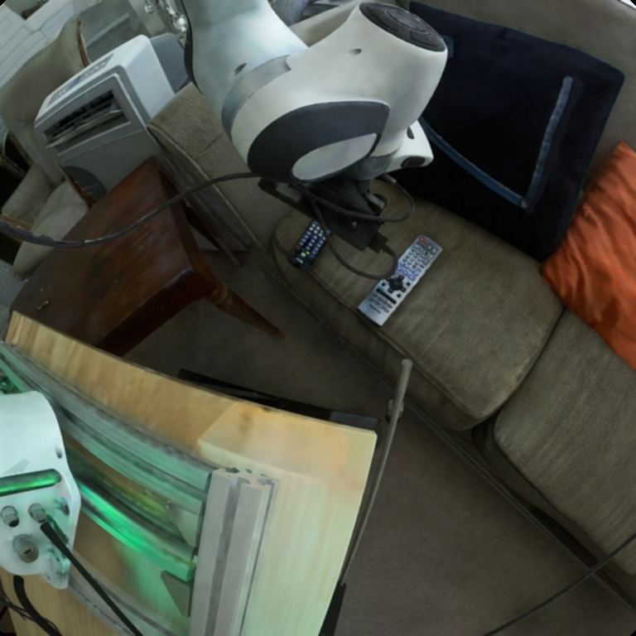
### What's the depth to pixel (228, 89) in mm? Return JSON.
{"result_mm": 164}

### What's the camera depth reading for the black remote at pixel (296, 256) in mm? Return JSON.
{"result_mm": 545}

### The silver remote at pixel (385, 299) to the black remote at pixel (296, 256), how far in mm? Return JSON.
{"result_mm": 177}

